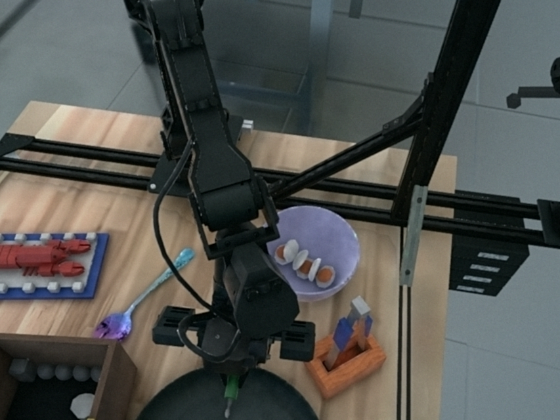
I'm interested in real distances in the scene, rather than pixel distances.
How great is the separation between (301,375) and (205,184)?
1.074 ft

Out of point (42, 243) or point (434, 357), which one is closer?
point (434, 357)

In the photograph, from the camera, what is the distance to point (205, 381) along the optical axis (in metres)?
0.619

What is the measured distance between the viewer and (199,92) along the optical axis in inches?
17.84

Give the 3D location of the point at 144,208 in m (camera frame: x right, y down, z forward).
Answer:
(-0.235, -0.003, 0.813)

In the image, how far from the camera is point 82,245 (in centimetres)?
74.3

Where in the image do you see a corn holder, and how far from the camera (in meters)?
(232,395), 0.569 meters

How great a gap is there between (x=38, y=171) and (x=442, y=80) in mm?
695

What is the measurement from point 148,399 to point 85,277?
0.706 feet

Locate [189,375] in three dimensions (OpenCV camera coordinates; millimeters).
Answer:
(-117, 214, 608)

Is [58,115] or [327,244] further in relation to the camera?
[58,115]

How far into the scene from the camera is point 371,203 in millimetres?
823

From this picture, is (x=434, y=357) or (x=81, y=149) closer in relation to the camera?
(x=434, y=357)

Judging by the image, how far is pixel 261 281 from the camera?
41.7 cm

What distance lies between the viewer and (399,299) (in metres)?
0.711

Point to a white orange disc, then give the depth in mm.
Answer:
[327,273], 700 mm

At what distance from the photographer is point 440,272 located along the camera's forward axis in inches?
29.13

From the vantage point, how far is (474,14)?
48.8 cm

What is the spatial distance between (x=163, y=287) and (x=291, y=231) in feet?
0.708
